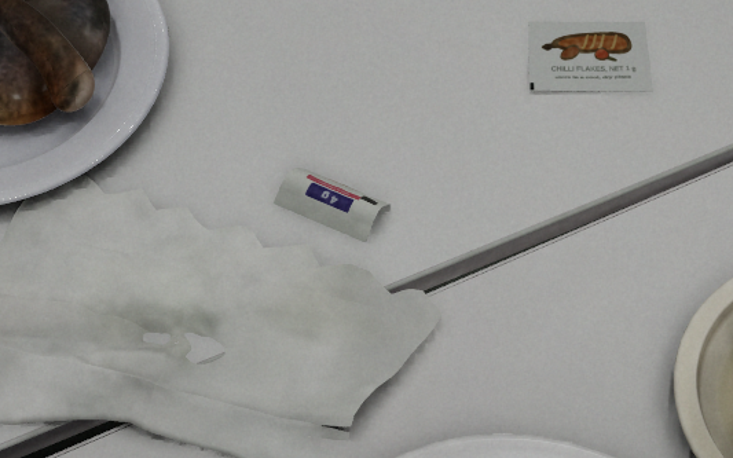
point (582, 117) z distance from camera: 844 millimetres
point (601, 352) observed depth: 765 millimetres
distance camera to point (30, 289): 781 millimetres
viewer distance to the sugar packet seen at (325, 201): 805 millimetres
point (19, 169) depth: 819 millimetres
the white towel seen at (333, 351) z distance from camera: 763 millimetres
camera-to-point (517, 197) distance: 816 millimetres
